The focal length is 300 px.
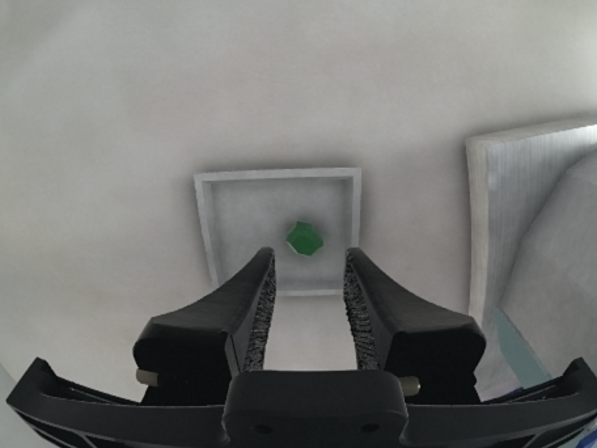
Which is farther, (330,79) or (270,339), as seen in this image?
(270,339)

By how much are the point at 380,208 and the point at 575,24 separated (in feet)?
0.625

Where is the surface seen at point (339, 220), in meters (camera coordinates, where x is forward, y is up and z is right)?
(0.158, 0.002, 0.022)

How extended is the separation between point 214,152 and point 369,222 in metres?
0.091

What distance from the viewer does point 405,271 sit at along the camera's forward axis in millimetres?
173

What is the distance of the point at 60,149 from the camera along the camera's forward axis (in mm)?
147

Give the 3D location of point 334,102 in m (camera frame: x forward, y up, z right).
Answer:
(0.137, 0.059, 0.017)

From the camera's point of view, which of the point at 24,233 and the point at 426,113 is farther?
the point at 24,233

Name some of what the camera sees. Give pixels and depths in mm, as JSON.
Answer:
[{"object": "ore", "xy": [300, 235], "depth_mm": 147}]

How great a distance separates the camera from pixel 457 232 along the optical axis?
0.162 m

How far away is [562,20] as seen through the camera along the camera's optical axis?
0.104 metres

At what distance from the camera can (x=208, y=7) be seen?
118 mm

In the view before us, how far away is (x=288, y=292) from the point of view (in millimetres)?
171

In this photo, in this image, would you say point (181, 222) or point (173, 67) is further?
point (181, 222)

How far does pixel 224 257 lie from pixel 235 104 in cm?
8.5

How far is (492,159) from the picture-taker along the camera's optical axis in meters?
0.122

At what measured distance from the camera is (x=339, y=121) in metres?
0.141

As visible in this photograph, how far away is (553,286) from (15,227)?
14.57 inches
